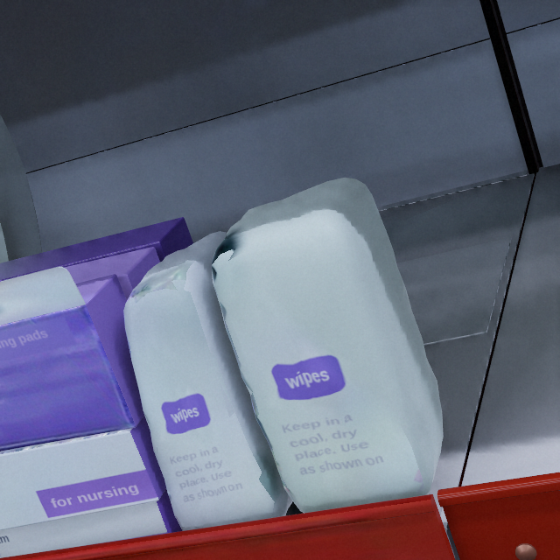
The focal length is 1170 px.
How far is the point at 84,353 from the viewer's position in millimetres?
525

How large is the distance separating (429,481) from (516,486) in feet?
0.164

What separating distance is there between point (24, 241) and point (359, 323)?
1.080ft

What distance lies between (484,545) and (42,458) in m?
0.207

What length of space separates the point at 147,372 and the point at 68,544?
110 millimetres

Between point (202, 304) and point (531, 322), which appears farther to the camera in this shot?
point (531, 322)

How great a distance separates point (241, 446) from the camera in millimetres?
533

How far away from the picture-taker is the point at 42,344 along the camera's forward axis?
0.529 meters

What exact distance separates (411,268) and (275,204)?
31.0cm

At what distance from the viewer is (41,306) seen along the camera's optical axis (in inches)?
20.49

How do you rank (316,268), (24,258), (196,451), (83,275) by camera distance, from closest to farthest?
(316,268) → (196,451) → (83,275) → (24,258)

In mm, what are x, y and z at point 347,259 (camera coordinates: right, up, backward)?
(28, 9, -486)

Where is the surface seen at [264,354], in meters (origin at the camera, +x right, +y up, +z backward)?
(-0.007, -0.033, -0.510)

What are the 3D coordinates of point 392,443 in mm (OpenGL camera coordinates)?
(49, -71, -512)

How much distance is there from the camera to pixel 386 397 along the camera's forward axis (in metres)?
0.505

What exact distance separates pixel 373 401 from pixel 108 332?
123mm

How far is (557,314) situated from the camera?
26.51 inches

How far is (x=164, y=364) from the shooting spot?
20.48 inches

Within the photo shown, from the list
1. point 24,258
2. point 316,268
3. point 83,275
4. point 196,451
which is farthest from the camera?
point 24,258

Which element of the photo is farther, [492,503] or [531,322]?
[531,322]

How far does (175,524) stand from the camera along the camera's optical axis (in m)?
0.562

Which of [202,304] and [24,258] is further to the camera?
[24,258]

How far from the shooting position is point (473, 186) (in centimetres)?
95.2
